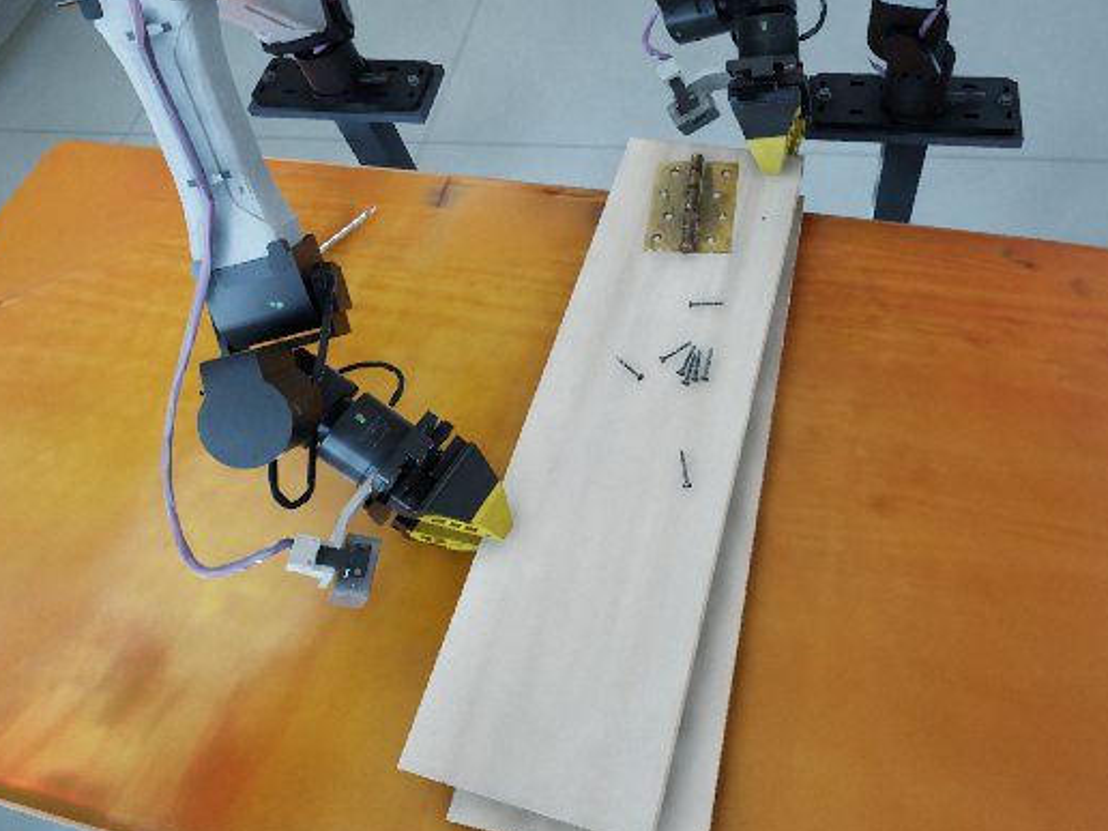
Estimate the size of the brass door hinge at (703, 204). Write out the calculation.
Real size ≈ 7.8 cm
Opposite edges: (650, 200), (736, 208)
Apparent size = √((736 − 650)² + (208 − 200)²) = 86 px
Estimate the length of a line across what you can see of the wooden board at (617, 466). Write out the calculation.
Real size ≈ 17.0 cm
Opposite edges: (520, 435), (729, 503)
Apparent size = √((729 − 520)² + (503 − 435)²) = 220 px
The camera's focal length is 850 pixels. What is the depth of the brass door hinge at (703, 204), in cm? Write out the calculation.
Distance = focal length × real size / apparent size = 850 × 7.8 / 86 = 77.1 cm
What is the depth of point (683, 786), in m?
0.549
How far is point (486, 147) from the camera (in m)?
1.946
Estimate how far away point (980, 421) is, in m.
0.685
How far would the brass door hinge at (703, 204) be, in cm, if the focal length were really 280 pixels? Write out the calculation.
Distance = focal length × real size / apparent size = 280 × 7.8 / 86 = 25.4 cm
